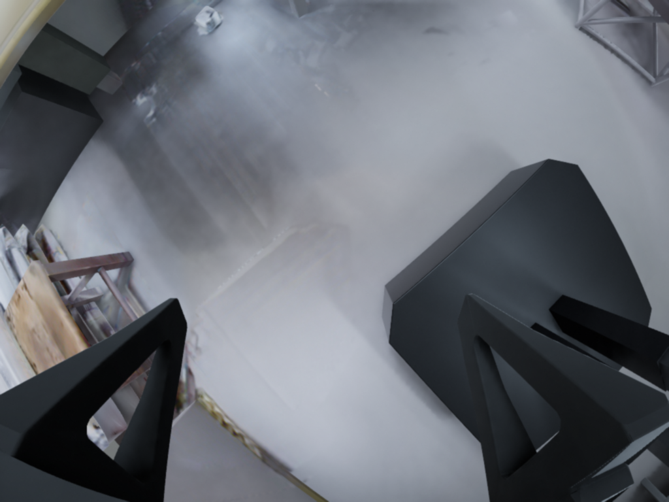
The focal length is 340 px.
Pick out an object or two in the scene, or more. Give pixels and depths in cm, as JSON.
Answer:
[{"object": "metal stand", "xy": [661, 77], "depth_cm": 71.6}, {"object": "wooden stool", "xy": [54, 340], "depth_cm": 57.6}]

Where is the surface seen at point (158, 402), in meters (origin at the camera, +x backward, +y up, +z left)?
(-0.089, -0.048, 0.055)

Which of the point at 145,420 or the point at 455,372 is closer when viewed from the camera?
the point at 145,420

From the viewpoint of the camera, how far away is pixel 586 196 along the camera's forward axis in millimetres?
633

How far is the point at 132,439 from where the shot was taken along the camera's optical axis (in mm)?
81

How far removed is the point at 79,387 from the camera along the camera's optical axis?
5.3 centimetres

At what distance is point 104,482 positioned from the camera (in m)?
0.054

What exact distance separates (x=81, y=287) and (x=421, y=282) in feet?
3.112

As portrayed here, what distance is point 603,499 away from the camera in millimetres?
43

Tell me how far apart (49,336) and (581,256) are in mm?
1260

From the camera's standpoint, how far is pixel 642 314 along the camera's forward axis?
2.102 feet

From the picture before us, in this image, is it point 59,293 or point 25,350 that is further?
point 59,293

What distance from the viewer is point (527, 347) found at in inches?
2.85

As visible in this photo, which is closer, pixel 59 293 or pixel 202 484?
pixel 202 484

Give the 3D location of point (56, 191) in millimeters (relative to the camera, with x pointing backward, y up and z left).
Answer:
(-972, 226, 1063)

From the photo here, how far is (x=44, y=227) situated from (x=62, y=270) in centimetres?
51.6

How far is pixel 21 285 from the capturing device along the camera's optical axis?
1.880 ft

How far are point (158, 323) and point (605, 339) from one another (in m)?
0.664
